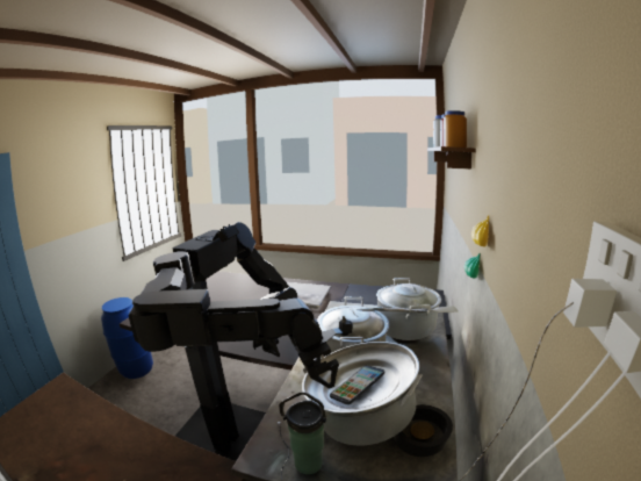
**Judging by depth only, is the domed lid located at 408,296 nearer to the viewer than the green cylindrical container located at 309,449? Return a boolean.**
false

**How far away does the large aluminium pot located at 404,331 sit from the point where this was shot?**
1205 mm

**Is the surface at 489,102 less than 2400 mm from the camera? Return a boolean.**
true

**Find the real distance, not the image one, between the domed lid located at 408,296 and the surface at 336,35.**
1541 mm

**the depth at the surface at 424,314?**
1184 mm

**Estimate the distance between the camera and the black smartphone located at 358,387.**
840 mm

